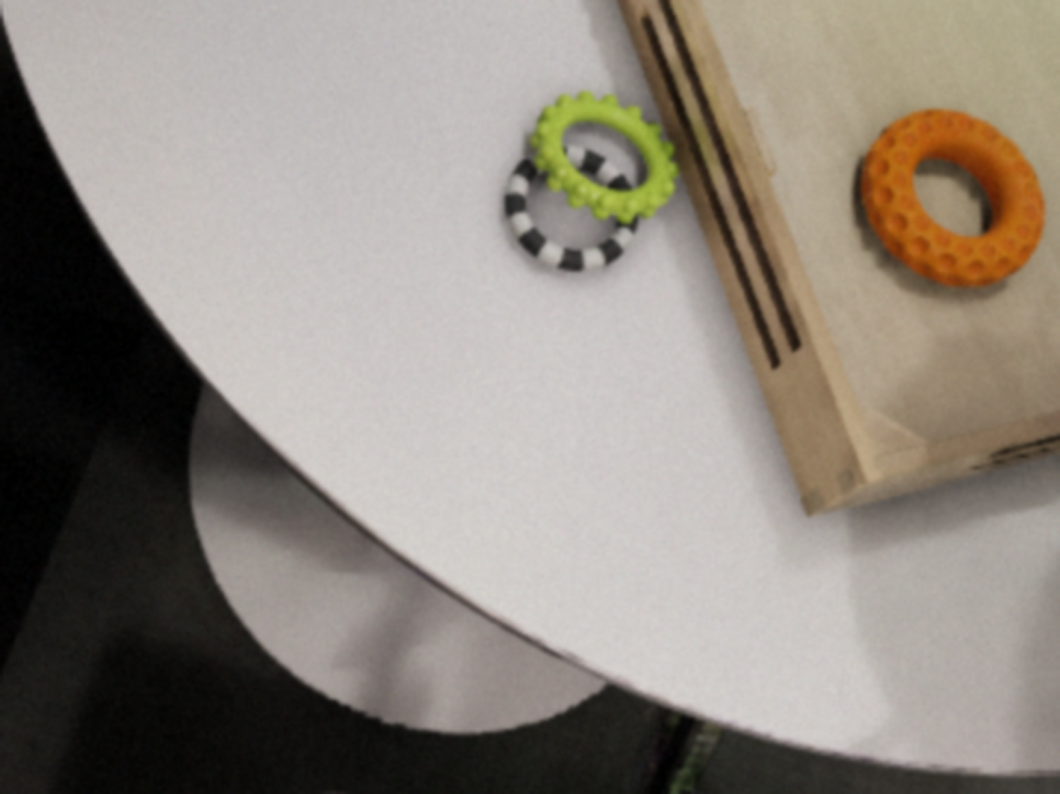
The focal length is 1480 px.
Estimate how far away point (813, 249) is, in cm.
67.0
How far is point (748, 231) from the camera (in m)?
0.627
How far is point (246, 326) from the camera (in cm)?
60.2
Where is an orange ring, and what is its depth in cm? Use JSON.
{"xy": [978, 255], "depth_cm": 66.1}
